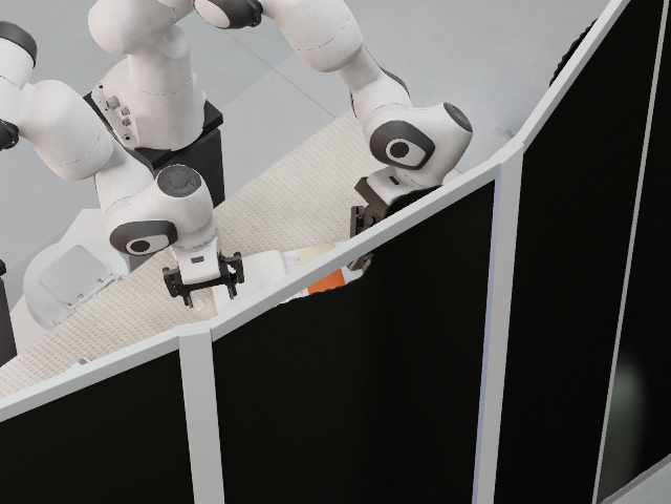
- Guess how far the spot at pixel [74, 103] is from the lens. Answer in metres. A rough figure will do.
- 4.0 metres.
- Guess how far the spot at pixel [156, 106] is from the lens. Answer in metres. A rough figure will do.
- 4.6 metres.
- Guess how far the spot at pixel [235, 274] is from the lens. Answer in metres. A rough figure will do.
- 4.4 metres.
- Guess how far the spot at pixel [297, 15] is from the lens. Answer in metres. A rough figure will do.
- 4.1 metres.
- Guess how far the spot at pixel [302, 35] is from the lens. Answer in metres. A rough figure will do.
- 4.1 metres.
